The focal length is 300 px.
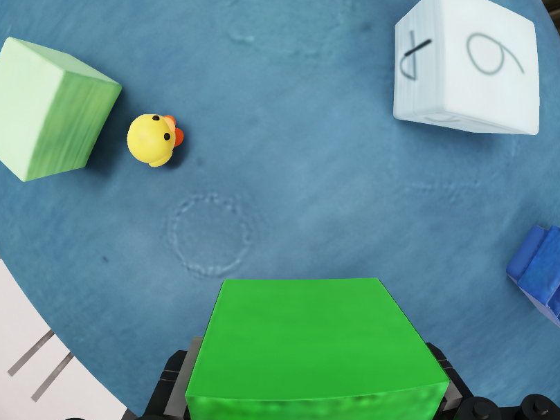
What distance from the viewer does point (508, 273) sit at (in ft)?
0.696

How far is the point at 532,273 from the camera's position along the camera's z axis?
180 mm

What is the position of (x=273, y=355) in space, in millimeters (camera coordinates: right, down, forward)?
(-1, 37, 70)

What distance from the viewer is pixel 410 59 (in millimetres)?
153

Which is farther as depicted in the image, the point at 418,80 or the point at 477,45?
the point at 418,80

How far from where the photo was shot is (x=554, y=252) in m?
0.167

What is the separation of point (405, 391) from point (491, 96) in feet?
0.463

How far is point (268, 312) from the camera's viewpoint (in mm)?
90

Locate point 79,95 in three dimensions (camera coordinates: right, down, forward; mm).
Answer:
(-118, -70, 141)

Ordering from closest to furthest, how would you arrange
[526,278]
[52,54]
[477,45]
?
[477,45] < [52,54] < [526,278]

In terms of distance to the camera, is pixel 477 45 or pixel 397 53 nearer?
pixel 477 45

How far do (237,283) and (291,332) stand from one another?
0.037 m

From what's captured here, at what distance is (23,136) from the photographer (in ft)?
0.405

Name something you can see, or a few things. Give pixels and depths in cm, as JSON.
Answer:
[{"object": "small yellow duck", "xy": [150, 131], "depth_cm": 16.2}, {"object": "white cube", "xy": [456, 54], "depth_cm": 11.4}, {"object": "green toy block", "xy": [261, 370], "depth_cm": 6.4}, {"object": "light green cube", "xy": [46, 126], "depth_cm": 12.7}]

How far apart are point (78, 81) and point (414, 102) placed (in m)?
0.193

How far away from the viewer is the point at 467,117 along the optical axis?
12.8 centimetres

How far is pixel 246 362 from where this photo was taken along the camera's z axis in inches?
2.62

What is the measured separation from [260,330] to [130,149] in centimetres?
14.3
